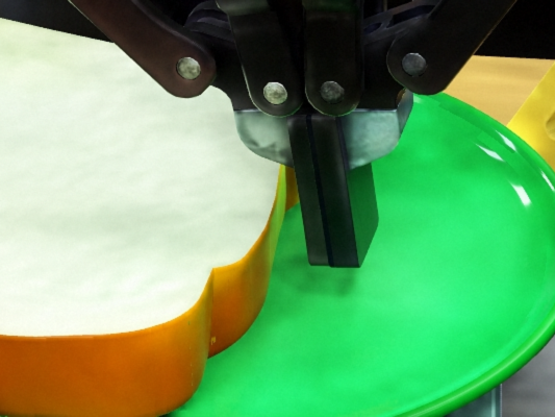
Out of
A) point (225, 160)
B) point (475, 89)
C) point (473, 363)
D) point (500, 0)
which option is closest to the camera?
point (500, 0)

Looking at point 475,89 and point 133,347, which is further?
point 475,89

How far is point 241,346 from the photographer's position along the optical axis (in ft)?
1.607

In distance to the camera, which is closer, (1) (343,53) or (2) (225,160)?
(1) (343,53)

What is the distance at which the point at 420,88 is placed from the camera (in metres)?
0.466

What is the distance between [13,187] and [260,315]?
0.201ft

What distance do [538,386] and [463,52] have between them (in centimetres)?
32.8

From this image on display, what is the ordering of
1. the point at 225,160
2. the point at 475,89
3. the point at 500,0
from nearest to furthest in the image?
1. the point at 500,0
2. the point at 225,160
3. the point at 475,89

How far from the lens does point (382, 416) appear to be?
46.4 centimetres

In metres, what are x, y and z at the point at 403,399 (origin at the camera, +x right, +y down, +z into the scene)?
(0.026, 0.040, 0.473)

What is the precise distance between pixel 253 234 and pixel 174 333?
38 mm

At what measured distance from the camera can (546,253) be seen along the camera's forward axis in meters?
0.519

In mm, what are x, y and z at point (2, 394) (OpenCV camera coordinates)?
(-55, 37, 460)

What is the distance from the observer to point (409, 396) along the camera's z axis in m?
0.474

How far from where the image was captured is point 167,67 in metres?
0.479

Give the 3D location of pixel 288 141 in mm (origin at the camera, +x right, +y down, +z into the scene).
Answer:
(2, -14, 487)

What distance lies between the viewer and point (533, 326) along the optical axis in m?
0.489

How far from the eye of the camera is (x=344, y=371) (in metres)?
0.484

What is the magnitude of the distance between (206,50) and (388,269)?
0.243ft

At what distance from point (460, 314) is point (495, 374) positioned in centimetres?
3.3

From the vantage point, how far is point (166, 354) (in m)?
0.464

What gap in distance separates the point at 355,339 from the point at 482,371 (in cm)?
3.2
